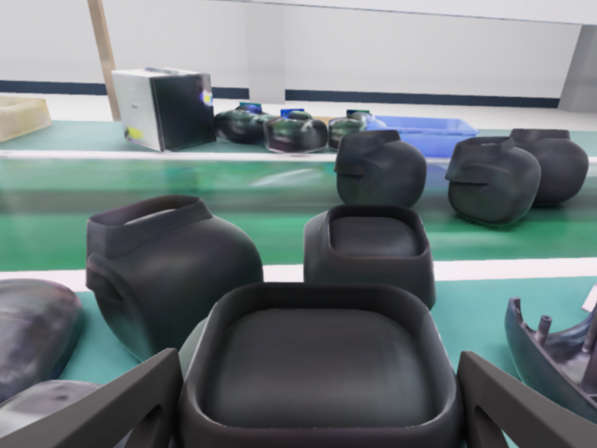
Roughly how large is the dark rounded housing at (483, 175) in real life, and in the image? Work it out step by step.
Real size ~ 12.3 cm
Edge pixels: (448, 164), (536, 193)
Size in pixels = sqrt((536 - 448)**2 + (193 - 164)**2) = 93 px
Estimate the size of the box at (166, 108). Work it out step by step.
Real size ~ 18.5 cm
Edge pixels: (119, 114), (212, 103)
Size in pixels = sqrt((212 - 119)**2 + (114 - 103)**2) = 94 px
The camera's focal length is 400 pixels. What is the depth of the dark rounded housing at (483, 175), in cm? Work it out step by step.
Depth = focal length * real size / size in pixels = 400 * 12.3 / 93 = 52.9 cm
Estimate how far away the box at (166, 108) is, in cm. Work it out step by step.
Depth = focal length * real size / size in pixels = 400 * 18.5 / 94 = 78.7 cm
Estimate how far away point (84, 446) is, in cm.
6.9
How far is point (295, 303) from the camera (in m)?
0.149
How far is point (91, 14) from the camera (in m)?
0.880
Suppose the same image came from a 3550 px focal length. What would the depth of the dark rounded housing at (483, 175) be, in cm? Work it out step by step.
Depth = focal length * real size / size in pixels = 3550 * 12.3 / 93 = 469.5 cm
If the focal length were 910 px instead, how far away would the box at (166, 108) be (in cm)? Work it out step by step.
Depth = focal length * real size / size in pixels = 910 * 18.5 / 94 = 179.1 cm
